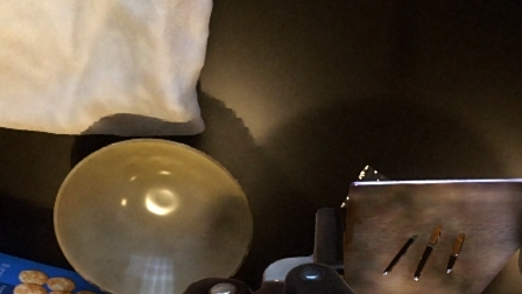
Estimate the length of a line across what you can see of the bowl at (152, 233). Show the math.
Physical span ≈ 16.4 cm
Edge pixels: (65, 257), (237, 181)
Span in pixels = √((237 - 65)² + (257 - 181)²) = 188 px
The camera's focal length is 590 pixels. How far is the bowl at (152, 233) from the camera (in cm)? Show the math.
Depth = focal length × physical span / span in pixels = 590 × 16.4 / 188 = 51.5 cm
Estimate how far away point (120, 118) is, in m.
0.50
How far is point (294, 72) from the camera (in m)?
0.53
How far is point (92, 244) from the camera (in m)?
0.53
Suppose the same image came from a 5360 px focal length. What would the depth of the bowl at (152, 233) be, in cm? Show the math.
Depth = focal length × physical span / span in pixels = 5360 × 16.4 / 188 = 467.6 cm
